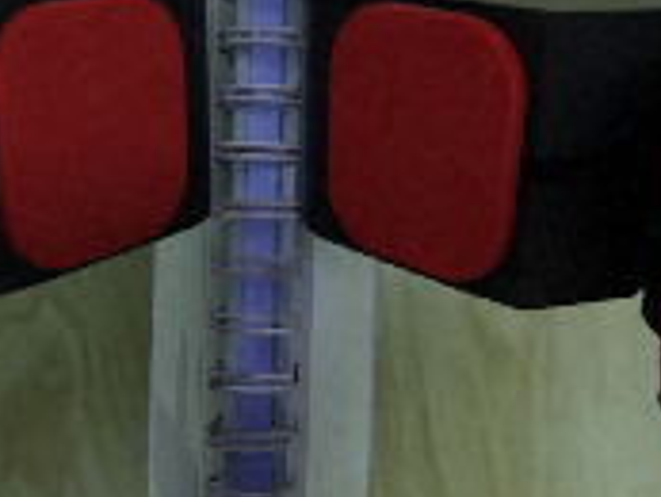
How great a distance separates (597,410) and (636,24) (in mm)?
275

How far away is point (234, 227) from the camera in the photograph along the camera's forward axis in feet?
0.481

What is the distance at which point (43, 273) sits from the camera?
126 mm

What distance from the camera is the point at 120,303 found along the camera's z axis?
0.355 metres

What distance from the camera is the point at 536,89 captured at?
11.1 cm

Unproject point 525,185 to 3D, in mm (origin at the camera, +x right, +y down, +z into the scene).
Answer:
(24, -8, 116)

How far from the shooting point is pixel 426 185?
0.405 feet

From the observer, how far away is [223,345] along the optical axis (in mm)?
150

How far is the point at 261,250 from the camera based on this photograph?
5.81 inches

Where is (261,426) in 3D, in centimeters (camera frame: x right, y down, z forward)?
(-1.0, 2.7, 14.7)

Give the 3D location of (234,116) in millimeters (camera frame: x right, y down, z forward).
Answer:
(-15, -20, 146)

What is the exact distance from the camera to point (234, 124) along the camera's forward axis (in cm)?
14.6

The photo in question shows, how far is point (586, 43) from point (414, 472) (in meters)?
0.272

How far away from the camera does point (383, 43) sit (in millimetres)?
122
